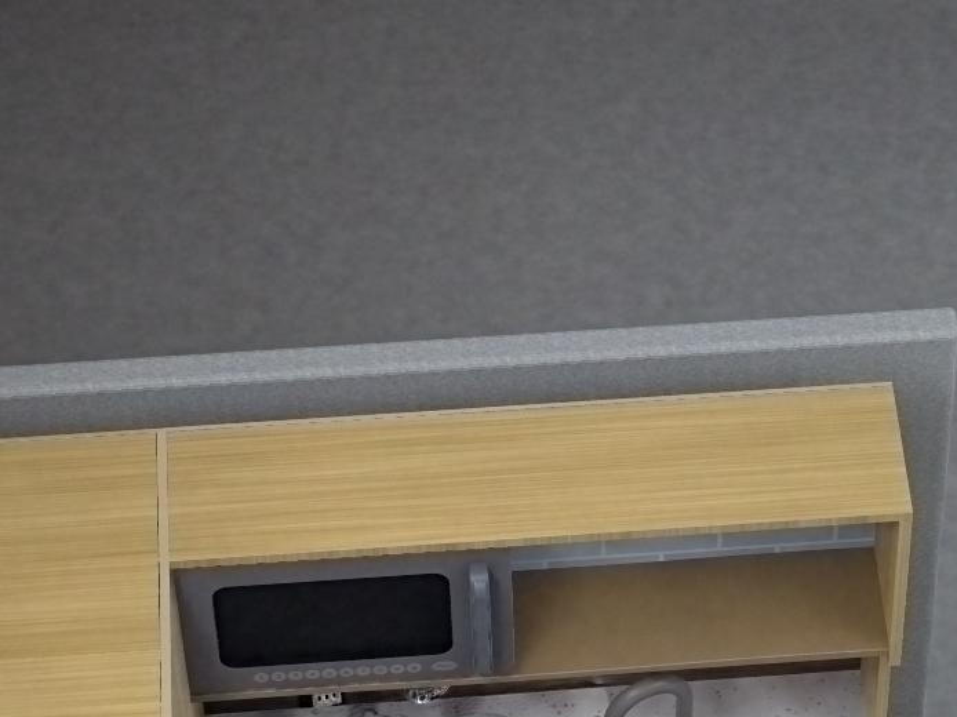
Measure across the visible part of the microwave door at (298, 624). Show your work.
Real size ~ 31.1 cm
Opposite edges: (180, 632), (512, 610)
Size in the image = sqrt((512 - 180)**2 + (632 - 610)**2) = 333 px
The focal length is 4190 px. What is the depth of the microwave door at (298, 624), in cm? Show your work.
Distance from the camera = focal length * real size / size in the image = 4190 * 31.1 / 333 = 391.3 cm
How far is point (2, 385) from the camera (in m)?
3.995
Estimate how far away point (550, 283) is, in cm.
545.9
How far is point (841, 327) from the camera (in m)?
4.055
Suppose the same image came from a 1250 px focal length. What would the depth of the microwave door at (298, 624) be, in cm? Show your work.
Distance from the camera = focal length * real size / size in the image = 1250 * 31.1 / 333 = 116.7 cm
